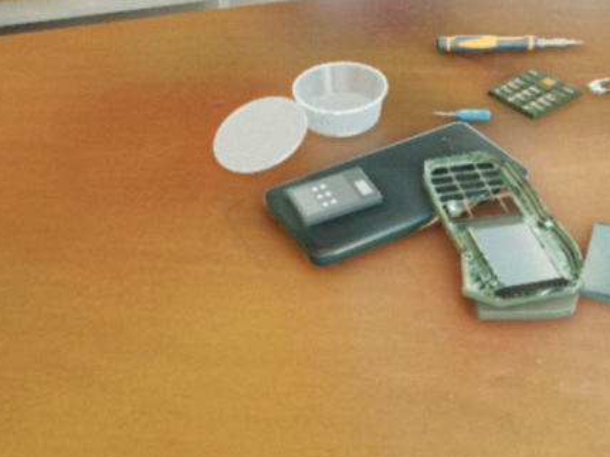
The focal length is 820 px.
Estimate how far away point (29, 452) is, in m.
0.42
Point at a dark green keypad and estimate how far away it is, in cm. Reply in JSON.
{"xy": [532, 97], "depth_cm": 61.9}
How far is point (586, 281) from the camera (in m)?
0.47
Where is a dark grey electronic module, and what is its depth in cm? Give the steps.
Position in the image: (317, 199)
Endpoints: (293, 208), (371, 183)
Size in pixels = √((371 − 293)² + (208 − 183)²) = 82 px
Real size ≈ 5.4 cm
Distance = focal length × real size / size in pixels = 820 × 5.4 / 82 = 54.0 cm
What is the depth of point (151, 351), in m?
0.46
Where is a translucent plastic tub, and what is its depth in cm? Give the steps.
Position in the image: (345, 115)
Endpoints: (214, 146), (386, 81)
Size in pixels = √((386 − 214)² + (146 − 81)²) = 184 px
Real size ≈ 13.9 cm
Distance = focal length × real size / size in pixels = 820 × 13.9 / 184 = 61.9 cm
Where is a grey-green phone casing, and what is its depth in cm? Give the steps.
Position in the image: (556, 303)
Endpoints: (473, 310), (575, 303)
Size in pixels = √((575 − 473)² + (310 − 303)²) = 102 px
Real size ≈ 5.6 cm
Distance = focal length × real size / size in pixels = 820 × 5.6 / 102 = 45.0 cm
